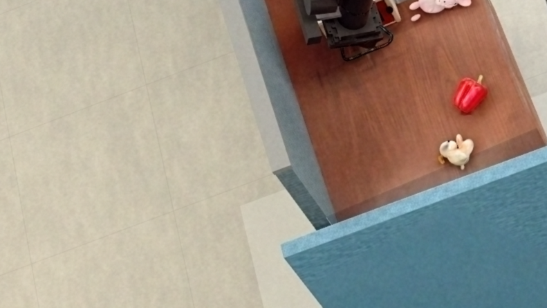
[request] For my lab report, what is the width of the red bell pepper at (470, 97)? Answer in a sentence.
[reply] To fit around the red bell pepper at (470, 97), the fingers should spread 5 cm.
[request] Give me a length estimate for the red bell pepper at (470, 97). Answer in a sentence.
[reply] The span of the red bell pepper at (470, 97) along its longest direction is 7 cm.
